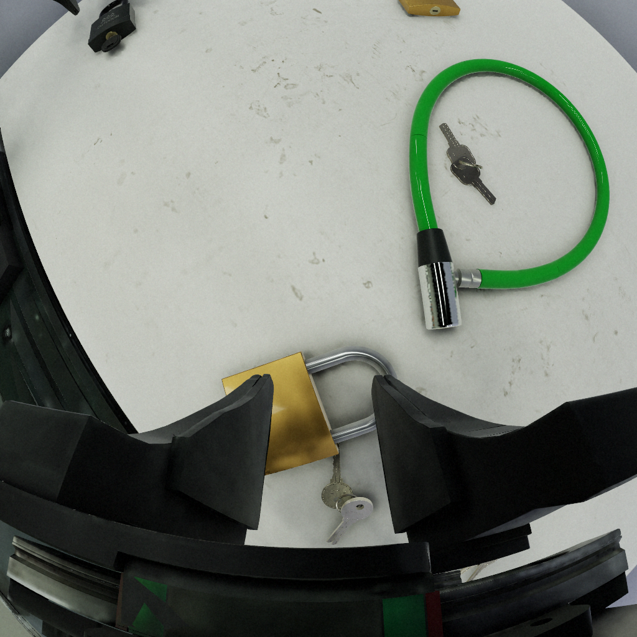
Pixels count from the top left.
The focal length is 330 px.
The green cable lock @ (443, 299) on the left side of the tool? Format: JSON -> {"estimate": false}
tool tip to the black padlock @ (108, 27), distance please
Report lengths in inches. Round it. Format: JSON -> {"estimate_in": 16}
Quick sanity check: is the surface at (466, 273) closer than 2 inches to the end effector tips? Format: JSON -> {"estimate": false}
Is the surface at (573, 119) right of the gripper or left of it? Format: JSON -> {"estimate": "right"}
Distance from the end of the fingers to the surface at (290, 381), please. Report lengths in inches. Round it. Format: JSON -> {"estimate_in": 2}
